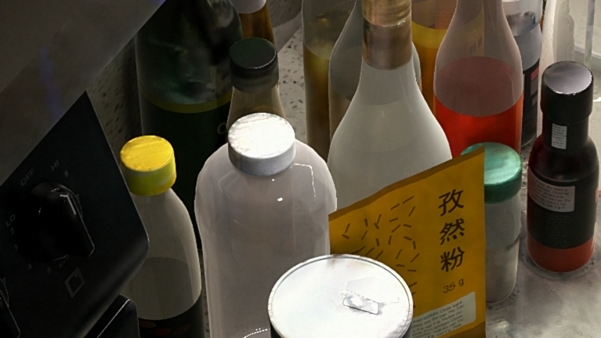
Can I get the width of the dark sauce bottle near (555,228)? Approx. 5 centimeters.
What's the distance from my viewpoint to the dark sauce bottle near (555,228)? Approx. 197 centimeters.
